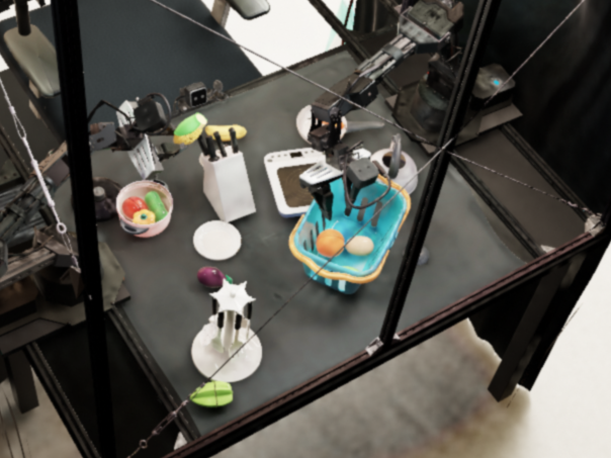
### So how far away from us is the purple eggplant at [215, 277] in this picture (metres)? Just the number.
2.22

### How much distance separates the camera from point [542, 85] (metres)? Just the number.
2.45

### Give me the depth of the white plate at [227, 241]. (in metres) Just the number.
2.31

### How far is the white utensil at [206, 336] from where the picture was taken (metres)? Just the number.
2.12

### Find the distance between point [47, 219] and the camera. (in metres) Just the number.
2.31

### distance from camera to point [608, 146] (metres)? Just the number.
2.31

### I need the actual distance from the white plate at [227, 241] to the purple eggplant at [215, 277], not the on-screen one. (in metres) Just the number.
0.12

